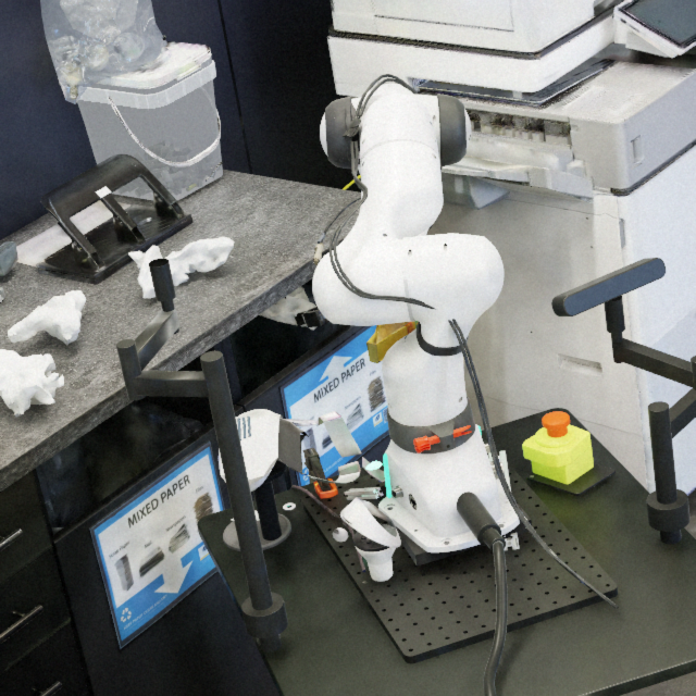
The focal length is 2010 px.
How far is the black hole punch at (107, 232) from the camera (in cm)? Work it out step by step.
True size: about 18.7 cm
Endpoints: (72, 178), (128, 264)
Size in pixels = sqrt((128 - 72)^2 + (264 - 178)^2) = 103 px
Depth = focal length * true size / size in pixels = 2010 * 18.7 / 103 = 364.9 cm
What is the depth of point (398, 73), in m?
3.942
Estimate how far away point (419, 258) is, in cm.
265.0
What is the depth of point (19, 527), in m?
3.044
